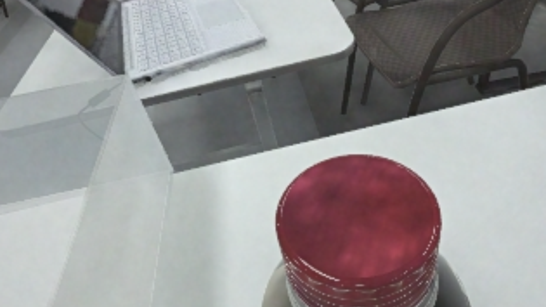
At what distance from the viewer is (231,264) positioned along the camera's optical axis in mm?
234

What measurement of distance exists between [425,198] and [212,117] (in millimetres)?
1664

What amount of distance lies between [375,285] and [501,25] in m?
1.243

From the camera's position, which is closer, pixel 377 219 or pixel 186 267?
pixel 377 219

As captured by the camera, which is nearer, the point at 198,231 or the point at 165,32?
the point at 198,231

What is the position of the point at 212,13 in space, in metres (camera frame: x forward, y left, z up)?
(0.759, 0.117, 0.275)

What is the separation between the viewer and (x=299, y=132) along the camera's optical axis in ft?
4.977

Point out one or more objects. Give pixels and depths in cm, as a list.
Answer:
- chair [432, 28]: 113.5 cm
- laptop [104, 32]: 68.7 cm

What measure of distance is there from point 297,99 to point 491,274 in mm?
1515

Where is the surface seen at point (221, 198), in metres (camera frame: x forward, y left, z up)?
(0.275, 0.037, -0.033)

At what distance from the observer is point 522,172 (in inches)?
9.35

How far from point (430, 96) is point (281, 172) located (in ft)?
4.656

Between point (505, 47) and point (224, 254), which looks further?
point (505, 47)

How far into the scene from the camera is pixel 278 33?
0.676 meters

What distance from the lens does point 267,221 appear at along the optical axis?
252 mm

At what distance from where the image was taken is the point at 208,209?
270 millimetres

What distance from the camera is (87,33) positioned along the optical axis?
2.029 ft

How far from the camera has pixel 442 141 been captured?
0.892 feet
